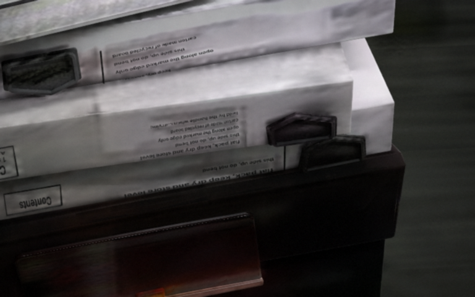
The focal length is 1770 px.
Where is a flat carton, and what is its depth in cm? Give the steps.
Location: (321, 100)
Edges: (166, 71), (180, 155)
Size in pixels = √((180 - 166)² + (155 - 71)²) = 85 px
True size ≈ 5.8 cm
Depth = focal length · true size / size in pixels = 1770 · 5.8 / 85 = 120.8 cm
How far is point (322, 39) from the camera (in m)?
1.206
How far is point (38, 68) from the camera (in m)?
1.159
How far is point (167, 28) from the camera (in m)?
1.165
